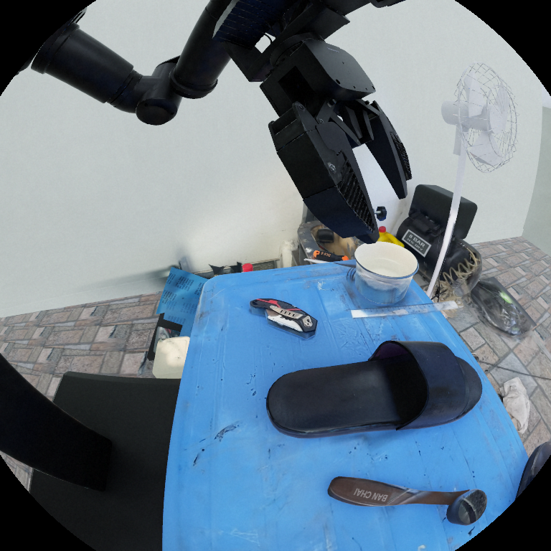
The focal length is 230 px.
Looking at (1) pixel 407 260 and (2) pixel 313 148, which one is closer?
(2) pixel 313 148

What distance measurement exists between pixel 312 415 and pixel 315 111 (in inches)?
10.63

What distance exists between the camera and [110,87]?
197 millimetres

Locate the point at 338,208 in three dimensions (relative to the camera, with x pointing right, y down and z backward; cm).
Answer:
(3.5, -3.7, -11.7)

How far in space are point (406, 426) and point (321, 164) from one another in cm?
24.9

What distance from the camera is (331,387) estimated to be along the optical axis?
0.23m

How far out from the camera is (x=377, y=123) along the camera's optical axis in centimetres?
16.0

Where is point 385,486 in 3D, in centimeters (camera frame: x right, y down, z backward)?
(10.8, 20.8, -13.4)

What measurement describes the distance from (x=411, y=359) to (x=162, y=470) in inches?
20.70

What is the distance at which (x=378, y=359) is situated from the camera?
251mm

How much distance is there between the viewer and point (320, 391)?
0.757 ft

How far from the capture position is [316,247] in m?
0.81

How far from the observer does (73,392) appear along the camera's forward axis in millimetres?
435

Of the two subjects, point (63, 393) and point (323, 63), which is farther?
point (63, 393)

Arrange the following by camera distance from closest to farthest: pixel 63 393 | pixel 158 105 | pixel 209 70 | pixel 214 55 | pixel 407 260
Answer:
pixel 214 55, pixel 209 70, pixel 158 105, pixel 407 260, pixel 63 393

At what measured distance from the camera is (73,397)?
0.42m

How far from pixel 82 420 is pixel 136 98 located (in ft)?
2.53

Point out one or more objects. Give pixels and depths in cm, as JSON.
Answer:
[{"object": "ruler", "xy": [393, 310], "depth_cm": 34.5}, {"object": "brown shoe brush", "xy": [338, 488], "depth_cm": 14.3}, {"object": "black slide sandal", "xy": [354, 405], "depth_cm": 21.0}]
